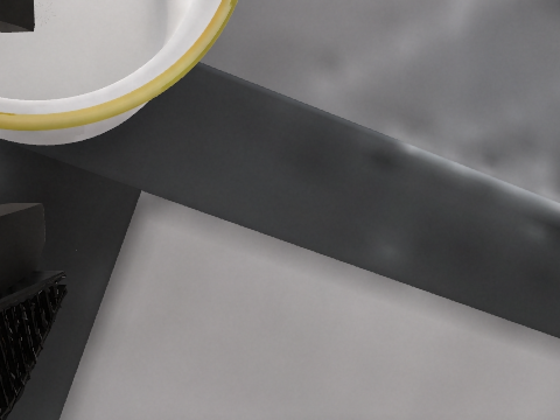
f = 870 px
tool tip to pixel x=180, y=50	0.038 metres
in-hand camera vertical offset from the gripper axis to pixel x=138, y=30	Up by 0.028 metres
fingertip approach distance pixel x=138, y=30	0.090 metres
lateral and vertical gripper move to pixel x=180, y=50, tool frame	Right by 0.032 metres and up by 0.016 metres
